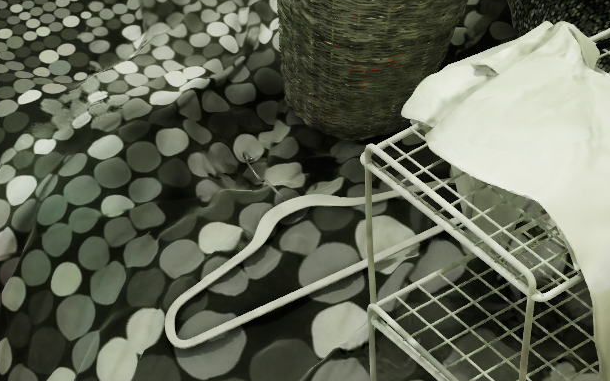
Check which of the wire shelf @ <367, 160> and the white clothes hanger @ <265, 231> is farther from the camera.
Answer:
white clothes hanger
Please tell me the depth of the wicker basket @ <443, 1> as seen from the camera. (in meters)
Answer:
1.82
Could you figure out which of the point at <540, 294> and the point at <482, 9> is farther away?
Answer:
point at <482, 9>
